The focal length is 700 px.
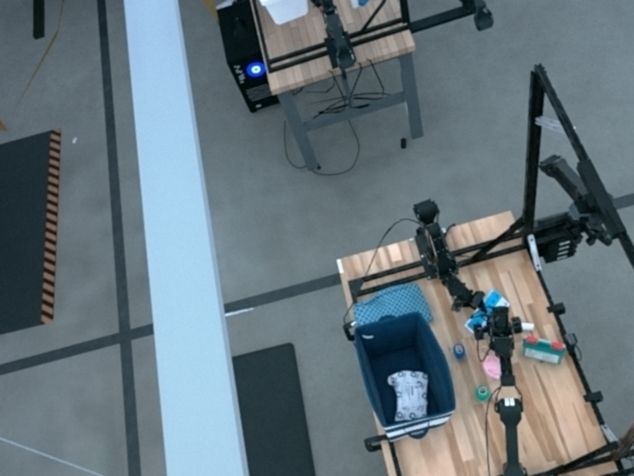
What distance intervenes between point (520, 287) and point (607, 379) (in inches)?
37.07

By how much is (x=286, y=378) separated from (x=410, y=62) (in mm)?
1784

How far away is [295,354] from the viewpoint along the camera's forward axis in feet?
12.365

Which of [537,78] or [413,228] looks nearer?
[537,78]

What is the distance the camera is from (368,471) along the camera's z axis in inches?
133.89

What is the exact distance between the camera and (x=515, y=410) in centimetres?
225.7

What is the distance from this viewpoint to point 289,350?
377.3 centimetres

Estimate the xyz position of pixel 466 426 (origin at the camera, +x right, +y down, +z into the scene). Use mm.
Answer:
(550, 697, 2589)

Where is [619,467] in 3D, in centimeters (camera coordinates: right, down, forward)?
(104.3, 78.9, 241.6)

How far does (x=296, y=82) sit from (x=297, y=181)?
0.858 meters

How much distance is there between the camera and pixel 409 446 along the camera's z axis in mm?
2600

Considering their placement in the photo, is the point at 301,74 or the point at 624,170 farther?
the point at 624,170

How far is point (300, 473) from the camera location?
345.4 cm

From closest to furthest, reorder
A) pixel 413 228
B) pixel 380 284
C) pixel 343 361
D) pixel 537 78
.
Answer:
pixel 537 78
pixel 380 284
pixel 343 361
pixel 413 228

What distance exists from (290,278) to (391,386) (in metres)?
1.402

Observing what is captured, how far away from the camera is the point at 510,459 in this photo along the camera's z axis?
2.310m

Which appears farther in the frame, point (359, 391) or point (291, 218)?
point (291, 218)

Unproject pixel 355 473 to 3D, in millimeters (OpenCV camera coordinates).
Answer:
(187, 1143, 3411)

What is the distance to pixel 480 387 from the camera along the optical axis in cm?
259.1

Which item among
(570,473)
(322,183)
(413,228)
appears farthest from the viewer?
(322,183)

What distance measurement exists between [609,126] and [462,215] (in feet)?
3.259

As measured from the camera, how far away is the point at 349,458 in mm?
3450

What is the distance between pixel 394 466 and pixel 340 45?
192.2cm
